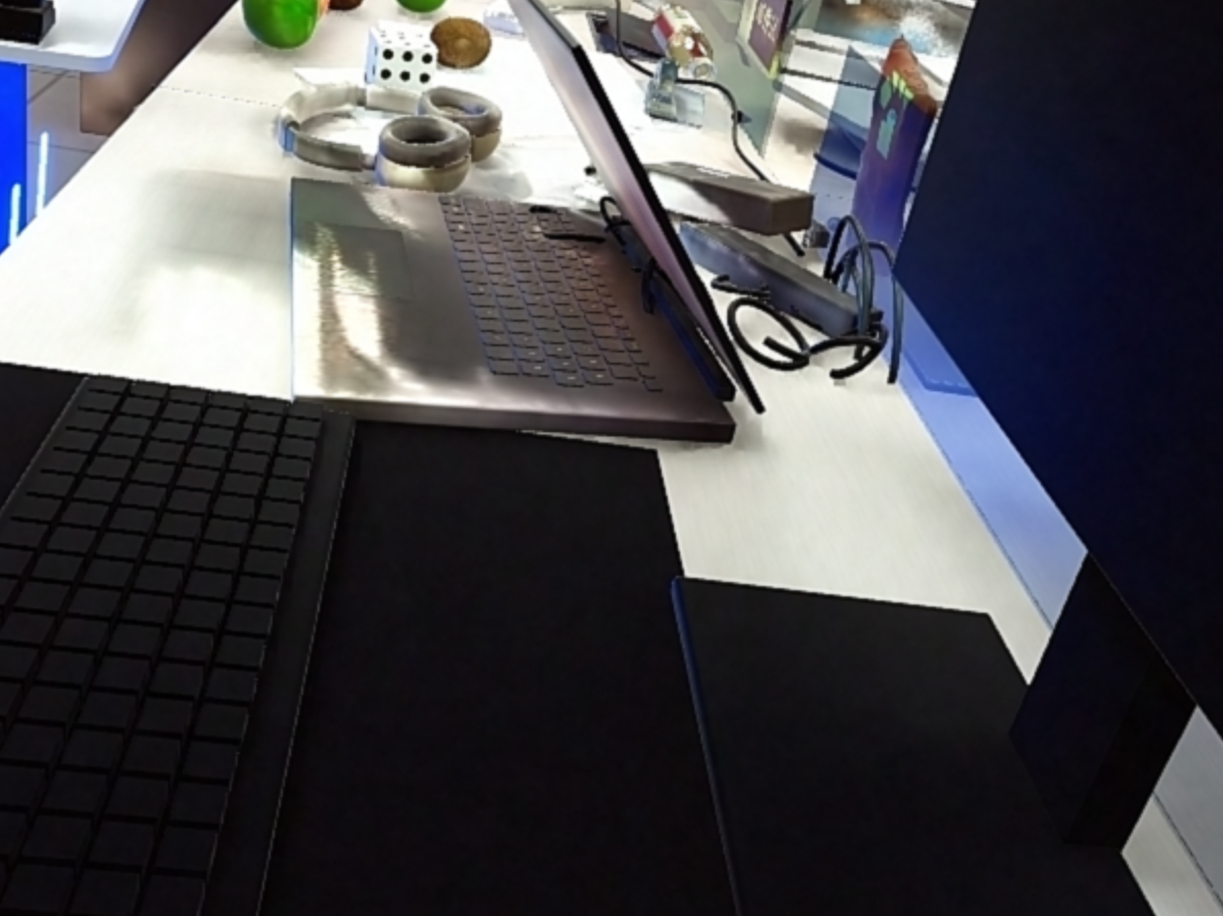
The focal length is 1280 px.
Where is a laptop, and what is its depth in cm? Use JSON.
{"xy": [504, 351], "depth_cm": 77.6}
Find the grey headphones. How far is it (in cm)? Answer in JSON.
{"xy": [423, 148], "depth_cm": 100.4}
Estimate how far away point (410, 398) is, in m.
0.702
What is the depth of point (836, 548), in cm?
67.9
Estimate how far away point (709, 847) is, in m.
0.471
